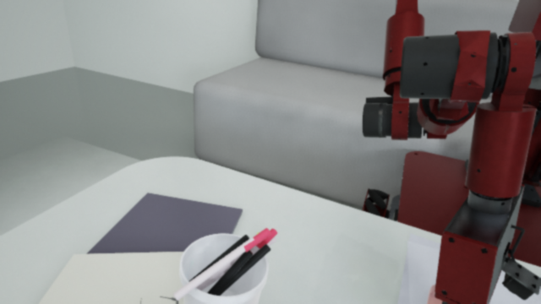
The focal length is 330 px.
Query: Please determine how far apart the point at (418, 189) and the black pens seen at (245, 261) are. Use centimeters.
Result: roughly 74.2cm
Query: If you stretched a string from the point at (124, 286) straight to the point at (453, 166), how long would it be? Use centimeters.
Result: roughly 101.3cm
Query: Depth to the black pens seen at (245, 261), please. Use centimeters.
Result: roughly 32.5cm
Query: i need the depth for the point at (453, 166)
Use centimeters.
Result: roughly 107.1cm
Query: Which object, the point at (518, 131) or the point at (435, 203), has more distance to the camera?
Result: the point at (435, 203)
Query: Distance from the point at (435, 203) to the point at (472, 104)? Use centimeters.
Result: roughly 51.0cm
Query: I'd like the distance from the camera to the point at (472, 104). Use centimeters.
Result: roughly 43.5cm
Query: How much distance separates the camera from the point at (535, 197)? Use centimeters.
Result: roughly 91.4cm
